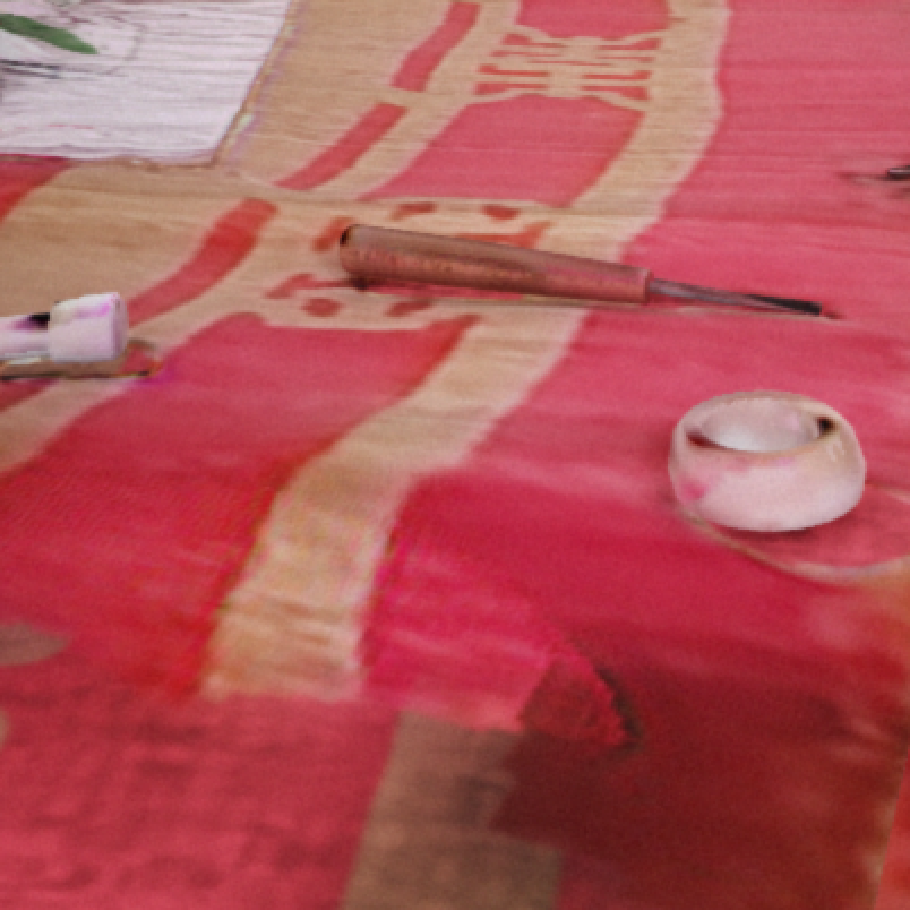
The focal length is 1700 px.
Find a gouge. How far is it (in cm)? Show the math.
Position in the image: (413, 254)
Edges: (339, 247), (821, 307)
Size in the image = sqrt((821 - 339)^2 + (307 - 247)^2) = 486 px
True size: about 16.5 cm
Distance from the camera = focal length * true size / size in the image = 1700 * 16.5 / 486 = 57.7 cm
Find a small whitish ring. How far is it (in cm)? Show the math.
Position in the image: (736, 465)
Edges: (670, 452), (866, 470)
Size in the image = sqrt((866 - 670)^2 + (470 - 452)^2) = 197 px
True size: about 5.0 cm
Distance from the camera = focal length * true size / size in the image = 1700 * 5.0 / 197 = 43.1 cm
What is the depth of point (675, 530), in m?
0.43
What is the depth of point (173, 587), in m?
0.41
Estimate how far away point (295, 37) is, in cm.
90.0
